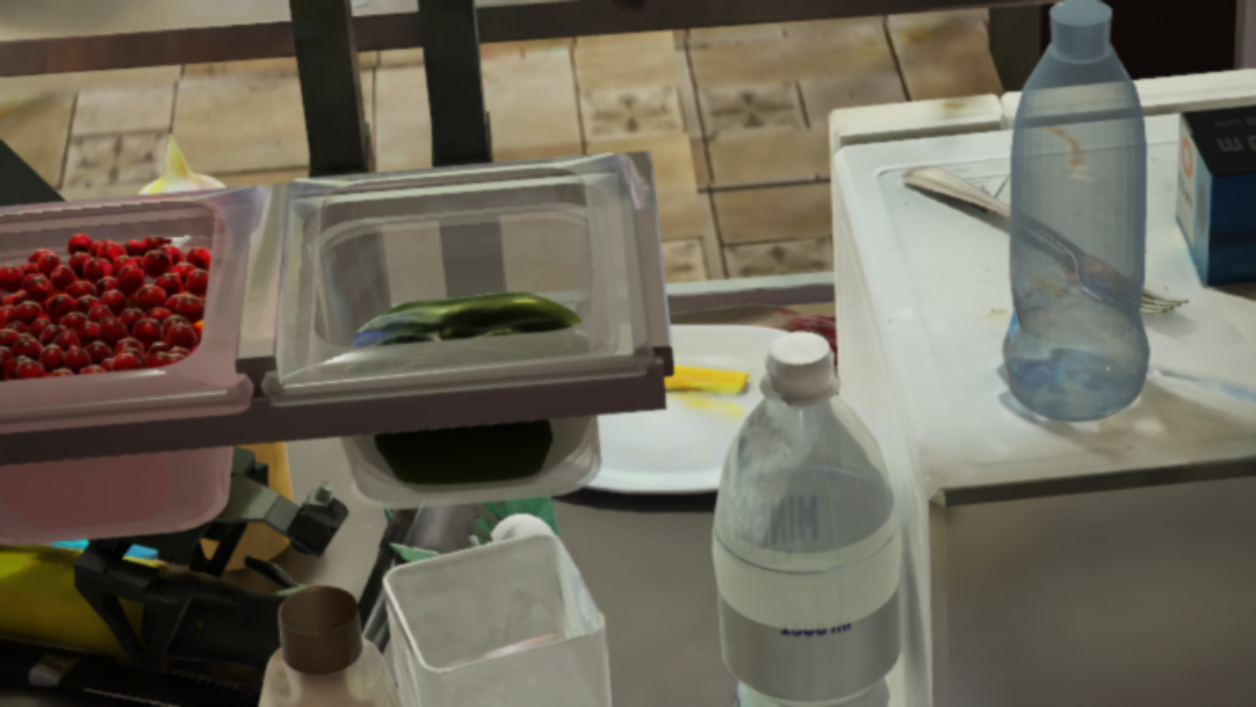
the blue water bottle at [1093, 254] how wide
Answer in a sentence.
I'd estimate 6 cm.

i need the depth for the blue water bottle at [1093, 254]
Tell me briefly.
Maybe 142 cm.

